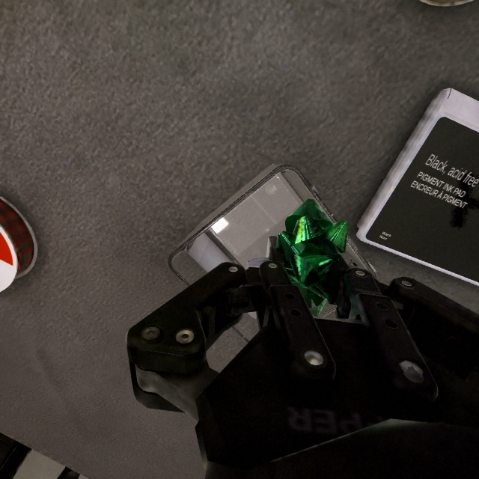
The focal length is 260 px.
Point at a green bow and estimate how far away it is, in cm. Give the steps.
Location: (304, 275)
Edges: (276, 247), (335, 264)
Size in the image = √((335 − 276)² + (264 − 247)²) = 61 px
Real size ≈ 3.1 cm
Distance from the camera = focal length × real size / size in the image = 260 × 3.1 / 61 = 13.2 cm
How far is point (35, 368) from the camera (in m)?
0.322
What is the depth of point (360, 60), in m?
0.188
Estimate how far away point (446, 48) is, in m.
0.183
